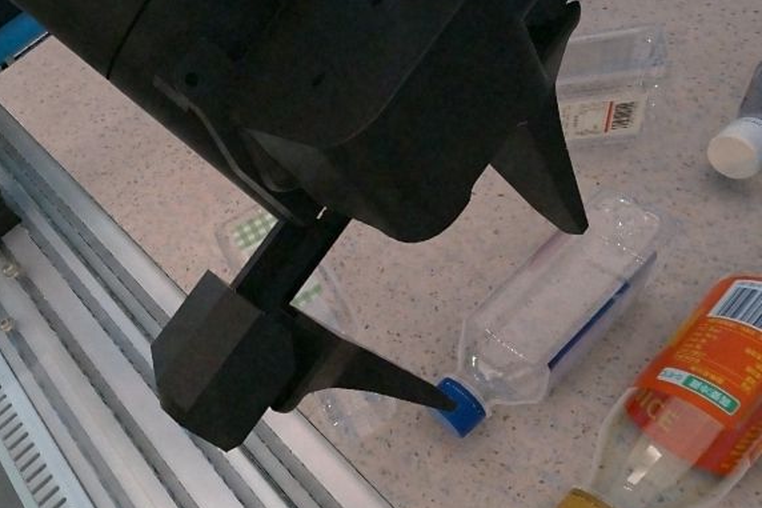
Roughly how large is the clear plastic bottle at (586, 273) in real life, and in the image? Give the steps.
True size ≈ 14.3 cm
Opposite edges: (465, 396), (654, 206)
Size in the image = √((654 − 465)² + (396 − 206)²) = 268 px
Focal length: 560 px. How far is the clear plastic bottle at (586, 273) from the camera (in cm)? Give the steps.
Depth = focal length × true size ÷ size in the image = 560 × 14.3 ÷ 268 = 29.9 cm
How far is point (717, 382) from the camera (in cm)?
24.3
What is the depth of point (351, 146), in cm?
9.7
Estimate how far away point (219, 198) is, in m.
0.456
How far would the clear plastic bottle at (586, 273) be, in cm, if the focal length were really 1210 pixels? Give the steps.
Depth = focal length × true size ÷ size in the image = 1210 × 14.3 ÷ 268 = 64.6 cm
